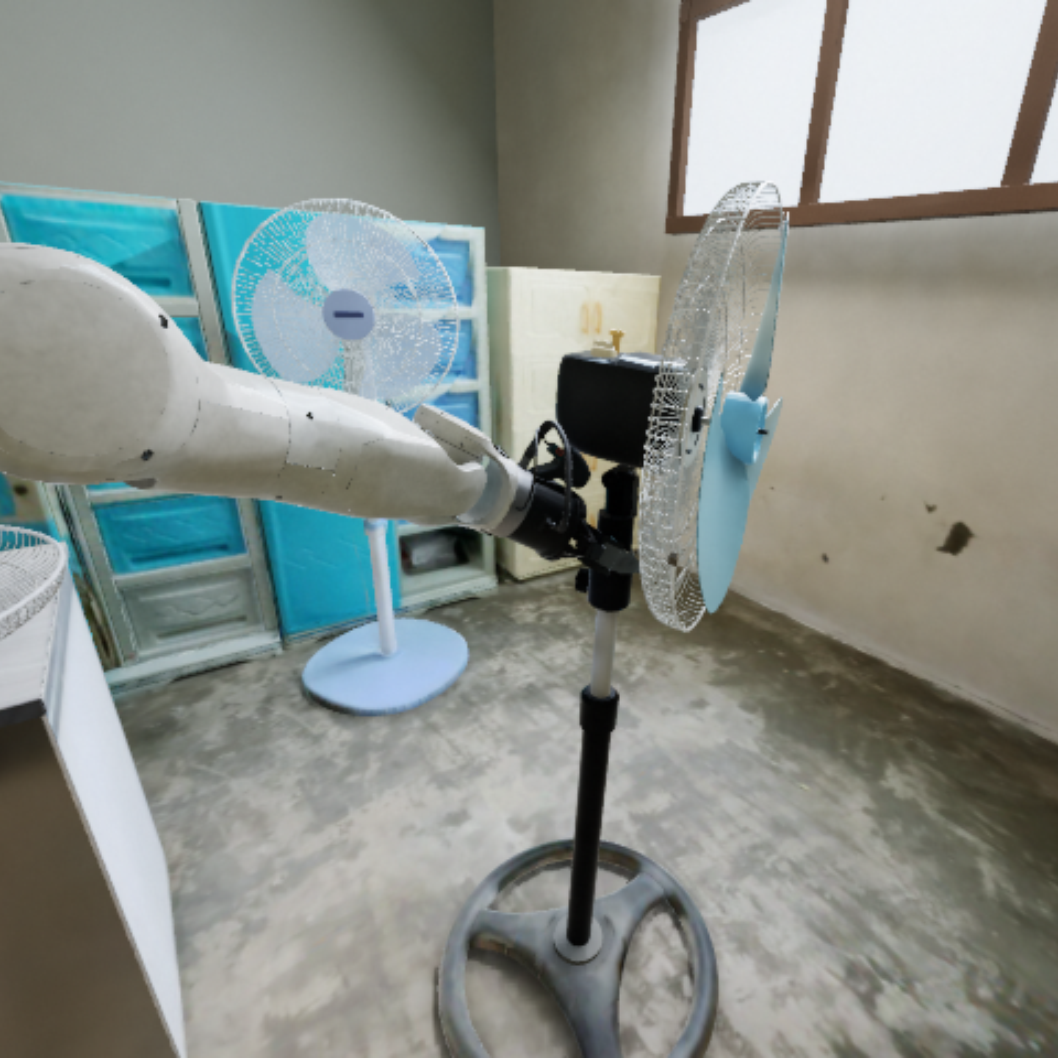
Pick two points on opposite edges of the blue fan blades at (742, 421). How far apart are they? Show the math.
Actual size ≈ 28.9 cm
Edges: (700, 591), (784, 256)
Size in pixels = √((784 − 700)² + (591 − 256)²) = 345 px
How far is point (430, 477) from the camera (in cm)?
48.2
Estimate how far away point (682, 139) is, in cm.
187.9
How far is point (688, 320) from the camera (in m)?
0.55
